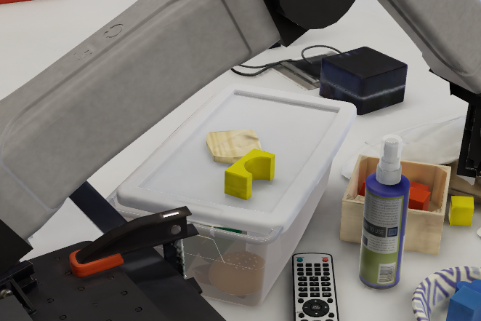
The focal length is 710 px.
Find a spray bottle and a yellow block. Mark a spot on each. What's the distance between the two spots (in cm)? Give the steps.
Spray bottle: pixel (391, 203), depth: about 78.6 cm
Yellow block: pixel (463, 209), depth: about 96.9 cm
Gap in the image plane: about 11.1 cm
Depth gap = 96.9 - 78.6 = 18.3 cm
Straight-line distance = sqrt(gap in the image plane^2 + depth gap^2) = sqrt(11.1^2 + 18.3^2) = 21.4 cm
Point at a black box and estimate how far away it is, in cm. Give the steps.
Pixel: (374, 75)
Edges: (320, 77), (406, 84)
Size in pixels = sqrt((406 - 320)^2 + (84 - 77)^2) = 86 px
Actual size: about 15.7 cm
Depth = focal length * actual size / size in pixels = 710 * 15.7 / 86 = 129.6 cm
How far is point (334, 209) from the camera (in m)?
1.001
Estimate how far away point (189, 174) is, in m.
0.842
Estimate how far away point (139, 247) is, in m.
0.616
